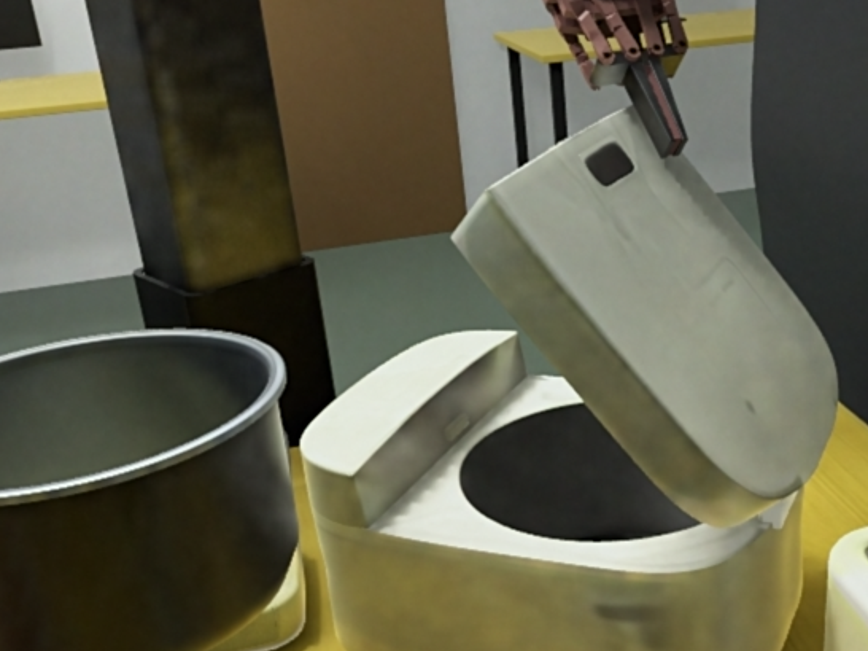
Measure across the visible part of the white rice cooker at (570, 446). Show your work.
Real size ≈ 32.9 cm
Opposite edges: (429, 340), (794, 613)
Apparent size = √((794 − 429)² + (613 − 340)²) = 456 px
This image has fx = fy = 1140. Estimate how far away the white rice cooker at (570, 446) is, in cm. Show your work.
Distance = focal length × real size / apparent size = 1140 × 32.9 / 456 = 82.2 cm
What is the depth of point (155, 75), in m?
1.01
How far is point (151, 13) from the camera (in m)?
0.99
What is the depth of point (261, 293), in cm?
111.9
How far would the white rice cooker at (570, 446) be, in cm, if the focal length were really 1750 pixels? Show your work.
Distance = focal length × real size / apparent size = 1750 × 32.9 / 456 = 126.3 cm
